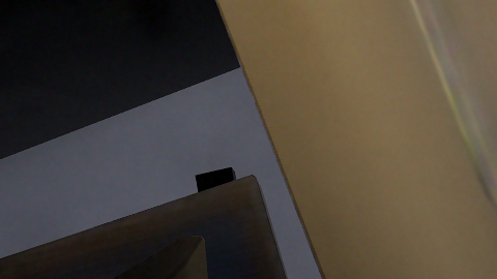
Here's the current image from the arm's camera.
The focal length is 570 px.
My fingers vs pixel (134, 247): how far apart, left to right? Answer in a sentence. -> In the left-right direction, pixel (134, 247) is displaced from the claw by 6.1 cm to the left.
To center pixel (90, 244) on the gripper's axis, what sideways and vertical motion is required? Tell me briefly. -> You'd move 7.3 cm to the left and 2.5 cm down.
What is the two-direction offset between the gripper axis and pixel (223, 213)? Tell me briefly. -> Go 3.6 cm to the left and 1.8 cm down.
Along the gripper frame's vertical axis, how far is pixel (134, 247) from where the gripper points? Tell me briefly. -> Move 2.6 cm down.
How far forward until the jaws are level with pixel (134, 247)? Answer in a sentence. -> Projected onto the approach axis, the distance from the fingertips to pixel (134, 247) comes to 5.2 cm.
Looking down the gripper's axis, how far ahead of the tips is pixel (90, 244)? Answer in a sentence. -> The forward distance from the fingertips along the gripper's pointing direction to pixel (90, 244) is 5.2 cm.
